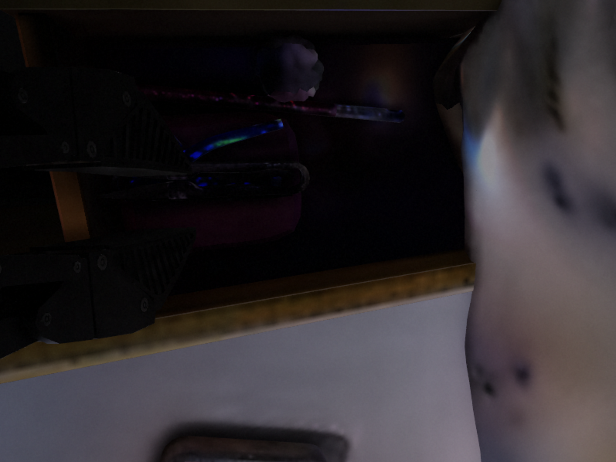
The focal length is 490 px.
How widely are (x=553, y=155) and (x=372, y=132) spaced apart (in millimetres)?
146

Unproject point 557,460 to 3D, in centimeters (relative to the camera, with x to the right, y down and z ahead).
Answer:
(13.4, 12.3, 25.2)

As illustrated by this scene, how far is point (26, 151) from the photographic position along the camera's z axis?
114mm

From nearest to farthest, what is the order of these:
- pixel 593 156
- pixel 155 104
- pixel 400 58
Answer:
pixel 593 156, pixel 155 104, pixel 400 58

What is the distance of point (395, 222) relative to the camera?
1.206 ft

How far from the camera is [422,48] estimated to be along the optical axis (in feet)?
1.116

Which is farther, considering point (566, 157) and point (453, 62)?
point (453, 62)

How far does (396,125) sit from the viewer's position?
0.349 meters

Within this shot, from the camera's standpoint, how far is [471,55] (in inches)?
9.97

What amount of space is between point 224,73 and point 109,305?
203 mm

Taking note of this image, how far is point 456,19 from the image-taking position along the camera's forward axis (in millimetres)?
286

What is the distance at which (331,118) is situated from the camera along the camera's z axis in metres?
0.335

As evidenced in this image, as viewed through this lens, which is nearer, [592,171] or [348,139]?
[592,171]

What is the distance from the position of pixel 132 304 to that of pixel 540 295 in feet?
0.589

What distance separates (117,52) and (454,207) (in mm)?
253

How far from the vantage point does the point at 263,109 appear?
31.4 cm

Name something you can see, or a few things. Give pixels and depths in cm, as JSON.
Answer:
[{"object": "black scissors", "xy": [161, 191], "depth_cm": 26.2}, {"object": "pen", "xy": [366, 112], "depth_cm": 33.1}, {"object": "shiny blue accessory", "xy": [204, 149], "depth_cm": 27.6}]

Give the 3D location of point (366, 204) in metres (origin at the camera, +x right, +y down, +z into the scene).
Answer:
(0.043, -0.019, 0.358)
